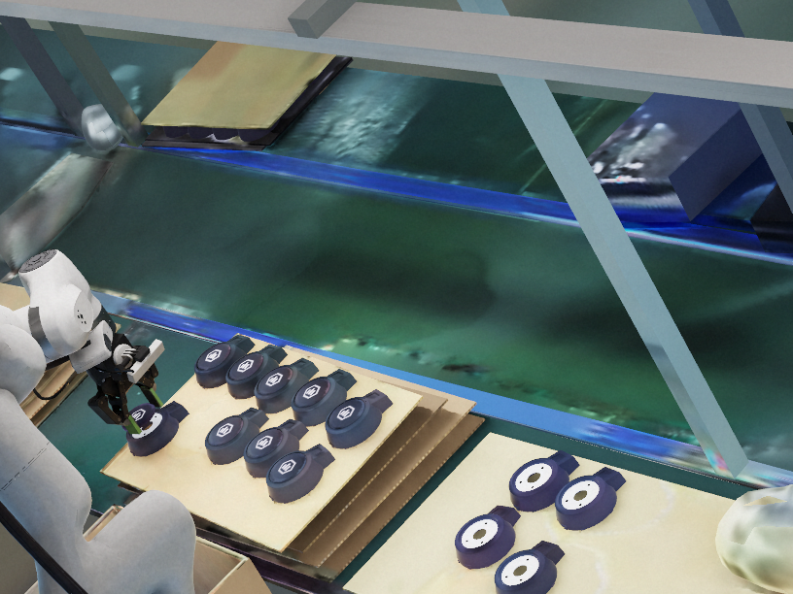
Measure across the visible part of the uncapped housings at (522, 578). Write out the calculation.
Actual size ≈ 10.6 cm
Endpoints: (495, 592), (560, 559)
Size in pixels = √((560 − 495)² + (592 − 559)²) = 73 px
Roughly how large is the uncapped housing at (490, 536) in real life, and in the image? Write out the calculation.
Actual size ≈ 10.1 cm
Endpoints: (456, 555), (515, 523)
Size in pixels = √((515 − 456)² + (555 − 523)²) = 67 px
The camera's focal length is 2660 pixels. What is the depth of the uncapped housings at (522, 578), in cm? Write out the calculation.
Distance from the camera = focal length × actual size ÷ size in pixels = 2660 × 10.6 ÷ 73 = 386.2 cm
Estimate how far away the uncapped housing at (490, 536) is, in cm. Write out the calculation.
Distance from the camera = focal length × actual size ÷ size in pixels = 2660 × 10.1 ÷ 67 = 401.0 cm
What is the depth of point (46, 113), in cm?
588.6
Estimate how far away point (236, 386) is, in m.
4.363
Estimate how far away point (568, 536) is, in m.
3.864
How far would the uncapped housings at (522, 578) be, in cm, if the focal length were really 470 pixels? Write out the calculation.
Distance from the camera = focal length × actual size ÷ size in pixels = 470 × 10.6 ÷ 73 = 68.2 cm
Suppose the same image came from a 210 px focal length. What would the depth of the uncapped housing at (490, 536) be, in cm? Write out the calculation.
Distance from the camera = focal length × actual size ÷ size in pixels = 210 × 10.1 ÷ 67 = 31.7 cm
